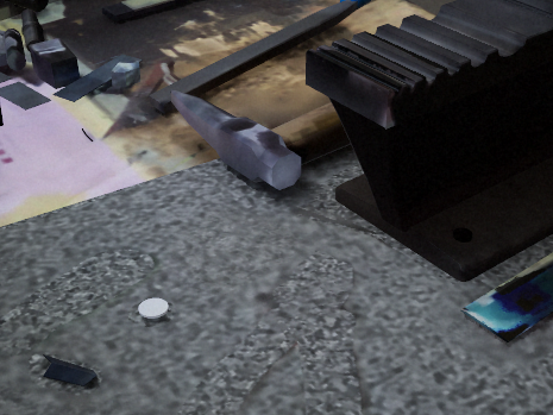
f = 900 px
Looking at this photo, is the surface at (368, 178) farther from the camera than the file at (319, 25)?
No

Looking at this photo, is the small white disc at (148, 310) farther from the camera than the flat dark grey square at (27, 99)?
No

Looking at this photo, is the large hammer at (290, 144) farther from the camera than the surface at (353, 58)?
Yes

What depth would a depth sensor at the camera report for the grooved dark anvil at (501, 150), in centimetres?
51.6 centimeters

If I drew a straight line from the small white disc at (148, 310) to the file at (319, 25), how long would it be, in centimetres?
43.3 centimeters

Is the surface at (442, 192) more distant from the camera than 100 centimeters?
No

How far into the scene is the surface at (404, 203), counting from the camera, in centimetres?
48.2 centimeters

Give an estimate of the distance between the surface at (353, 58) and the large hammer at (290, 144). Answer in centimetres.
12.4 centimeters

